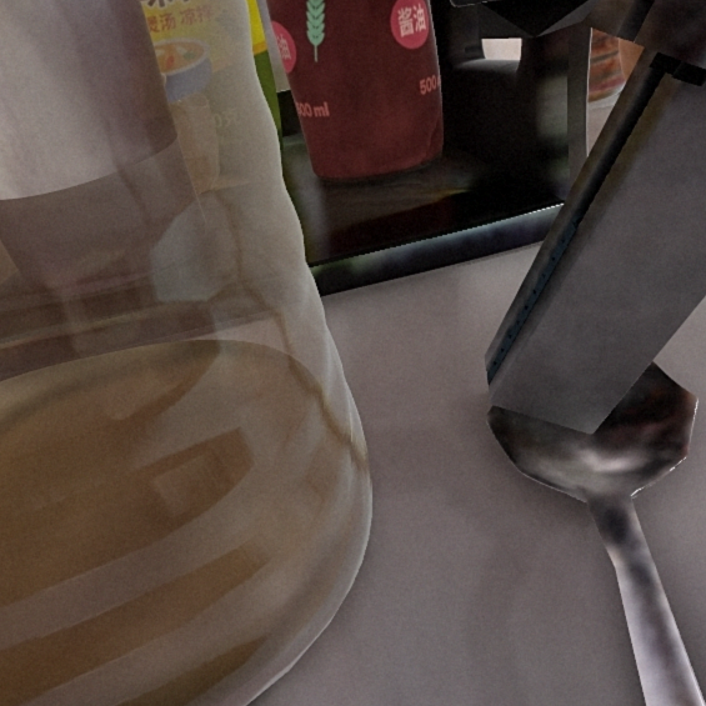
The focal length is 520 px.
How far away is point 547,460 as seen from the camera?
0.399ft

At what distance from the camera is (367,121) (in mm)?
249

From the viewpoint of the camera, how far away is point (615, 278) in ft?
0.311

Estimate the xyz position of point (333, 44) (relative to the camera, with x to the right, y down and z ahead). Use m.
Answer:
(-0.009, -0.144, 0.229)

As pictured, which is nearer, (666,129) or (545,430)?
(666,129)

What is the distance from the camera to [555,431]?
0.131 meters

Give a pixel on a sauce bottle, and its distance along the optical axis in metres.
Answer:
(379, 83), 0.240 metres

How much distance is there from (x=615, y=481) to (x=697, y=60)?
3.14 inches

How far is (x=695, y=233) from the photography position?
88 mm

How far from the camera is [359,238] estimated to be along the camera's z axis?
0.690 feet

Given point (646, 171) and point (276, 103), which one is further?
point (276, 103)

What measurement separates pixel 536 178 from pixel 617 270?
0.457 ft

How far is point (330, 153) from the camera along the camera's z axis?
0.867ft

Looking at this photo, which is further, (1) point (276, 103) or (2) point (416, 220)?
(1) point (276, 103)

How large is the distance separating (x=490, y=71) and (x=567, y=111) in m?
0.051

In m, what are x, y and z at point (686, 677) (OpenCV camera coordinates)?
(0.046, 0.044, 0.079)

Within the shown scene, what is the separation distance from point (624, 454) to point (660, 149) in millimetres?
68

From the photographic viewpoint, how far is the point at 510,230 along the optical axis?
0.673ft
